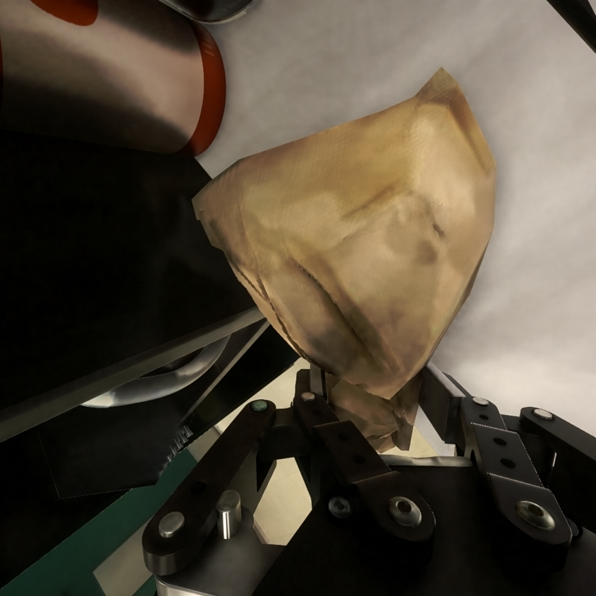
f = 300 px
Question: Which lies at the greater depth: pixel <36, 9> or pixel <343, 446>?
Answer: pixel <36, 9>

Question: How far away from the viewer does the crumpled brown paper bag at <354, 260> sit in cm? Just the number.
Answer: 11.1

Question: Is the separation between pixel <450, 404> and the camera under 24 cm? Yes or no?
Answer: Yes

Question: What's the 3D distance the crumpled brown paper bag at <354, 260> to pixel <345, 232> in cm? Just the number.
Answer: 1.1

Question: How far from pixel <450, 404> is pixel <446, 137> in cm? Just the number.
Answer: 10.2

Question: Work out how far pixel <446, 137> is from the camera's viewpoint. (Unit: cm) Just the number.
Answer: 10.7

